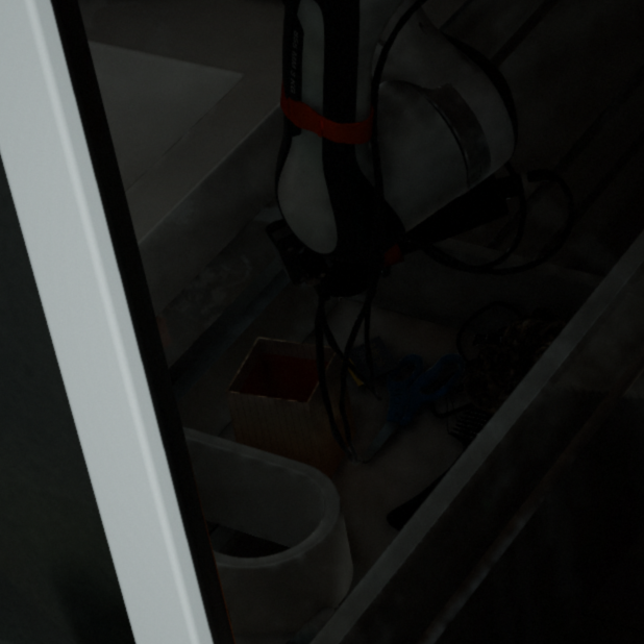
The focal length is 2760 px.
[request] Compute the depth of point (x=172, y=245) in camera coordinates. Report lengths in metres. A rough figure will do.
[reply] 2.1 metres.
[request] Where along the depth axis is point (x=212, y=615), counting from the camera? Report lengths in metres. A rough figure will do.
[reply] 1.3 metres.
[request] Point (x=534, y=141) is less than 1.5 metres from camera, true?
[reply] No.
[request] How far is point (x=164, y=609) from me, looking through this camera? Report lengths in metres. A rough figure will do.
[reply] 1.3 metres.
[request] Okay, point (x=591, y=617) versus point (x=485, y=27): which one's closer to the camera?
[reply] Point (x=485, y=27).
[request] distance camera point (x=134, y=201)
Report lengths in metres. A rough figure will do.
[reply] 2.1 metres.
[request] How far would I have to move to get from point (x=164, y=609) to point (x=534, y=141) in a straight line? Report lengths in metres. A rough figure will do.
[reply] 1.3 metres.
